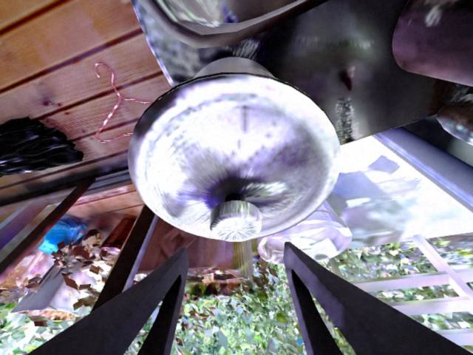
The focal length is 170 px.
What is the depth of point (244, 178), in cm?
13.4
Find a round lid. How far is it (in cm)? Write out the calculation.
Position in the image: (245, 176)
Edge pixels: (128, 158), (341, 158)
Span in pixels = 341 - 128 = 213 px
Real span ~ 17.0 cm
Depth = focal length * real span / span in pixels = 170 * 17.0 / 213 = 13.6 cm
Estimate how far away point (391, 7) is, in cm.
21.5
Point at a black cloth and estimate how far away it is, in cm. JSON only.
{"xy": [37, 154], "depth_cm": 66.4}
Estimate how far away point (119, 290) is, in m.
0.328
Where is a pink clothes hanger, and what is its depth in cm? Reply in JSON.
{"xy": [111, 112], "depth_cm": 58.8}
